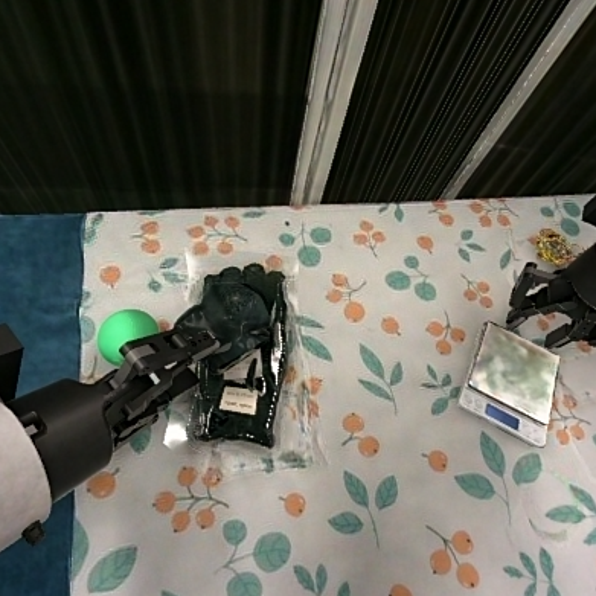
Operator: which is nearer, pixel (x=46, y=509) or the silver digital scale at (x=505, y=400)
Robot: pixel (x=46, y=509)
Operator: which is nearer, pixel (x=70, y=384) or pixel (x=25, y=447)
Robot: pixel (x=25, y=447)
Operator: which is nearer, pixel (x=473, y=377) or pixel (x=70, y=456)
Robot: pixel (x=70, y=456)
